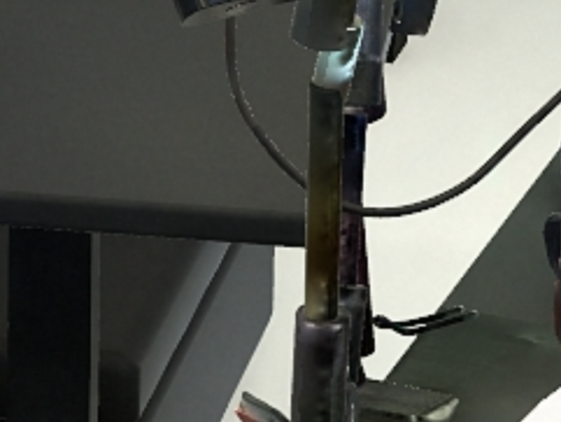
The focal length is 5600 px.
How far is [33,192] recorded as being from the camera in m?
2.944

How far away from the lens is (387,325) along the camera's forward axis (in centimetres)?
258.8

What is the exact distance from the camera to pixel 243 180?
9.725ft

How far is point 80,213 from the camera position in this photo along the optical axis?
115.79 inches

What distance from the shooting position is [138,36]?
313.6 centimetres

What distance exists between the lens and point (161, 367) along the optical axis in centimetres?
385.5

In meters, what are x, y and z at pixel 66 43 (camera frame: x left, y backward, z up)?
(0.119, -3.124, 0.093)

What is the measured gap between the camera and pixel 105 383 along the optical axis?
377.7 centimetres

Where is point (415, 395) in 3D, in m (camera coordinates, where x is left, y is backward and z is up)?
(-0.063, -2.601, -0.086)

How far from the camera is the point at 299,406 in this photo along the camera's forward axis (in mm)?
2467

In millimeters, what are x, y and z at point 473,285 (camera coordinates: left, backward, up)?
(-94, -2718, -36)

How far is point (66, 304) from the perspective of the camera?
3.313m
